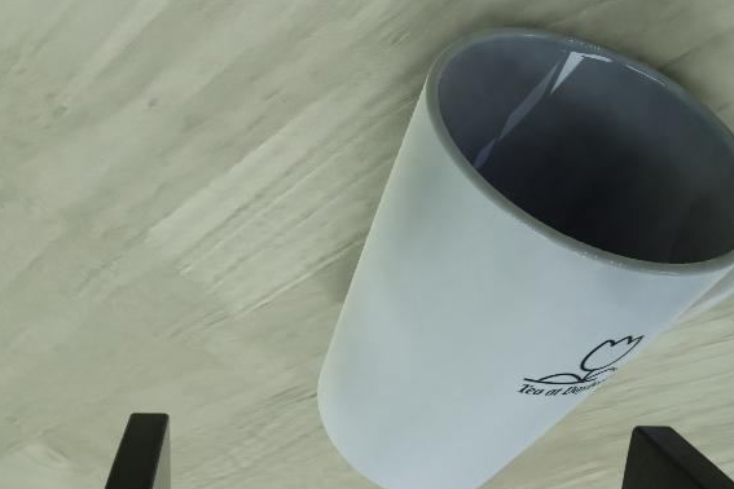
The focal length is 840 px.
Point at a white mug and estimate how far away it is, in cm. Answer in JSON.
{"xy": [445, 315], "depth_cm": 20.4}
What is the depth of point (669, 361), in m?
0.30
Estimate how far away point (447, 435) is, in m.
0.24
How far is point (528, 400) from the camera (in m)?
0.22
